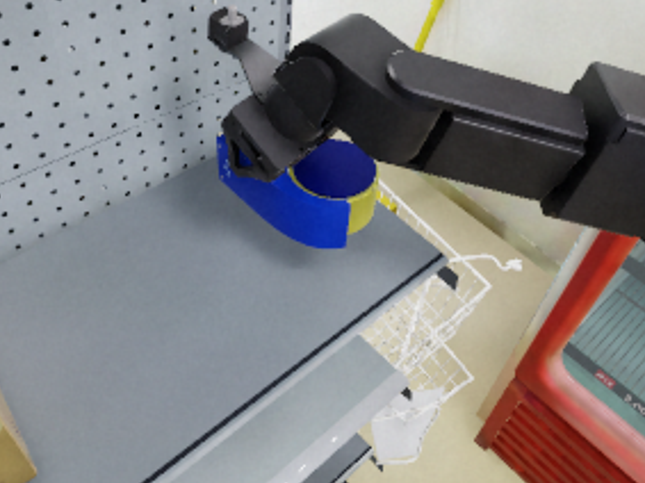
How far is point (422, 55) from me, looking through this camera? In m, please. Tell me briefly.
0.442 m.

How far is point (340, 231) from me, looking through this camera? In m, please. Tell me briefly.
0.594 m.

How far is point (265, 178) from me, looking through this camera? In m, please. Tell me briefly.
0.548 m.

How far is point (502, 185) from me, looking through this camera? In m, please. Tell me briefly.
0.482 m.

